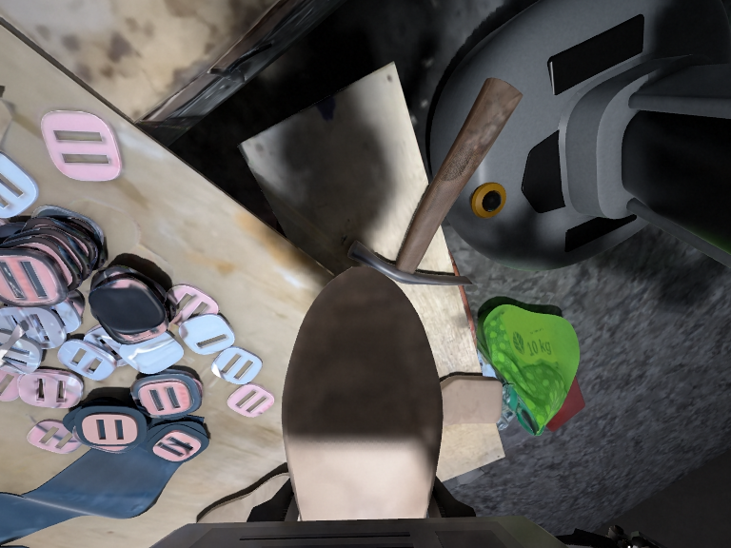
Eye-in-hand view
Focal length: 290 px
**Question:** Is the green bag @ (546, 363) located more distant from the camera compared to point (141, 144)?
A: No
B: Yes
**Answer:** B: Yes

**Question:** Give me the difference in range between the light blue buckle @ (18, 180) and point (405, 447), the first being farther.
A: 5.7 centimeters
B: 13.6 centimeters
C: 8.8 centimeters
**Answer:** C: 8.8 centimeters

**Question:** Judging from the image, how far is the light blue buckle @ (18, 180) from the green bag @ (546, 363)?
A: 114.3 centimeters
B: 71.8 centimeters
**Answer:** A: 114.3 centimeters

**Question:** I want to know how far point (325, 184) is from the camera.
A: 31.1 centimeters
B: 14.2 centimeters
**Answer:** A: 31.1 centimeters

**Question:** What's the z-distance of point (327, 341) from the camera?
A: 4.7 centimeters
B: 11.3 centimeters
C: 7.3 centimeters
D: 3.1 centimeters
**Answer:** B: 11.3 centimeters

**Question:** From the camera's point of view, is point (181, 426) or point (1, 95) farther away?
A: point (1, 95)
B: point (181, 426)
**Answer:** B: point (181, 426)

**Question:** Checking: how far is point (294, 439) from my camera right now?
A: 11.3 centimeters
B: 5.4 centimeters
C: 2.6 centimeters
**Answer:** A: 11.3 centimeters

